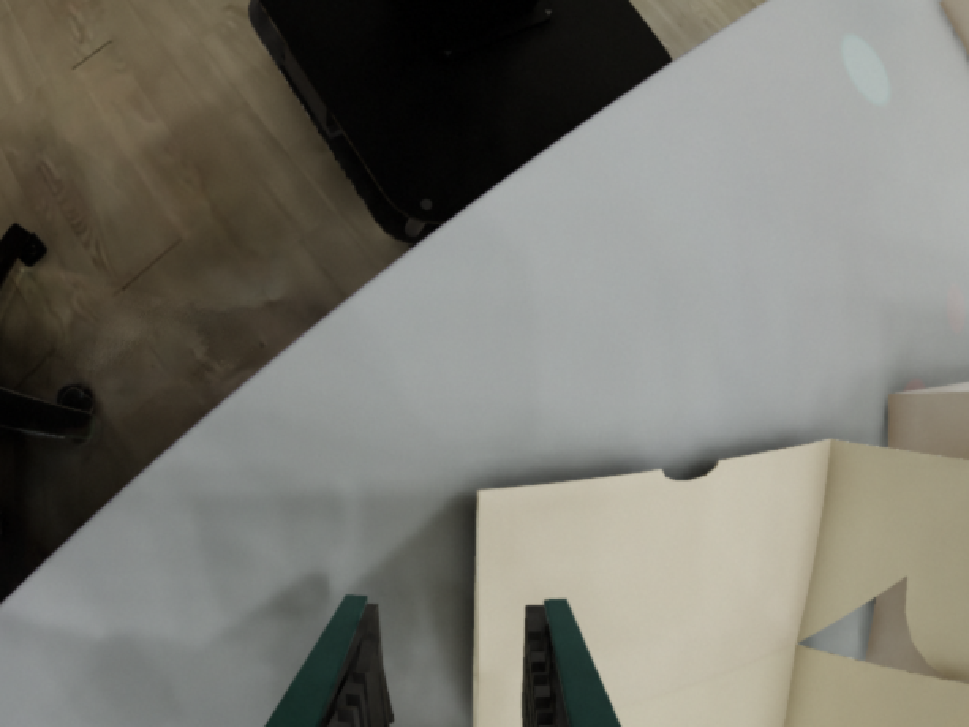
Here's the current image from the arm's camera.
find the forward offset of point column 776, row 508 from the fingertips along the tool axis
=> 6.6 centimeters
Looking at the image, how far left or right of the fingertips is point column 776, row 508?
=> right 9.7 centimeters
